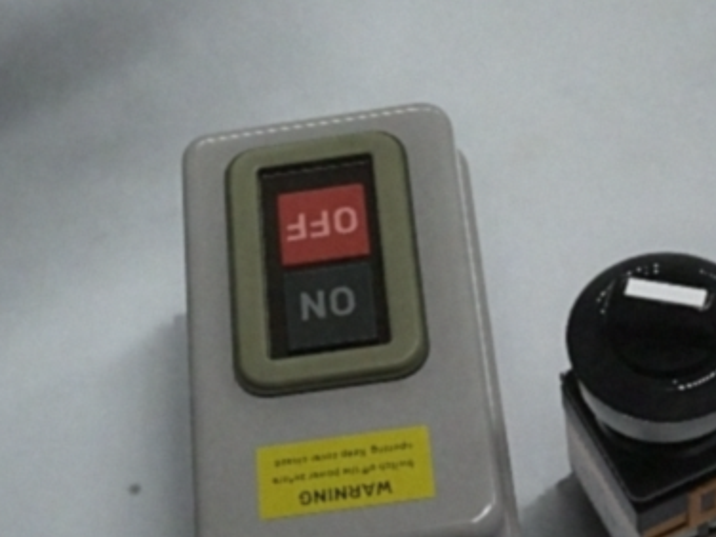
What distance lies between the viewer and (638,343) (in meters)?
0.319

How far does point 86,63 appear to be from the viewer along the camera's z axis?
18.02 inches

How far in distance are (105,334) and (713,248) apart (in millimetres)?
130

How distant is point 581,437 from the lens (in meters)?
0.354

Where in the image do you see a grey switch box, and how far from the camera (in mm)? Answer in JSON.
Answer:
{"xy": [345, 398], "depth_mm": 337}

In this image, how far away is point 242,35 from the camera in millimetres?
456

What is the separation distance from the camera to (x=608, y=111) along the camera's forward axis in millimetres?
430

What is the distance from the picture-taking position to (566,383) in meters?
0.347

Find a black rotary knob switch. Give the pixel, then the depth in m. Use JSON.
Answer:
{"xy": [642, 383], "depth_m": 0.316}

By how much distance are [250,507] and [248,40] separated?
0.158 metres

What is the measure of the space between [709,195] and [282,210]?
104mm

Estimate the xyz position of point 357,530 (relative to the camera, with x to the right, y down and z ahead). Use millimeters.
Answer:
(0, 43, 323)

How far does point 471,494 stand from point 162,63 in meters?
0.169

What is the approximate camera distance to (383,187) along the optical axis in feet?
1.171

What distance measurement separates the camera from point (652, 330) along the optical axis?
317 millimetres

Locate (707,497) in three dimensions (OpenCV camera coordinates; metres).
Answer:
(0.062, 0.041, 0.344)
